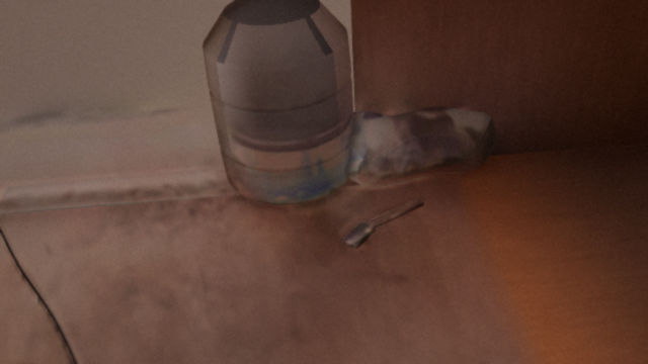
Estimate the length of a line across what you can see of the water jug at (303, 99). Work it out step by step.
True size ~ 24.3 cm
Endpoints: (211, 105), (353, 97)
Size in the image = sqrt((353 - 211)**2 + (105 - 97)**2) = 142 px
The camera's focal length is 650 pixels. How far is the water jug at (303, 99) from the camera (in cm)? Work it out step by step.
Depth = focal length * true size / size in the image = 650 * 24.3 / 142 = 111.2 cm
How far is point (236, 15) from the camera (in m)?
1.04
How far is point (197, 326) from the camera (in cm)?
94.0
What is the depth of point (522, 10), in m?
1.09
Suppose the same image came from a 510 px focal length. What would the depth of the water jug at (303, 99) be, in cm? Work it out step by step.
Depth = focal length * true size / size in the image = 510 * 24.3 / 142 = 87.3 cm
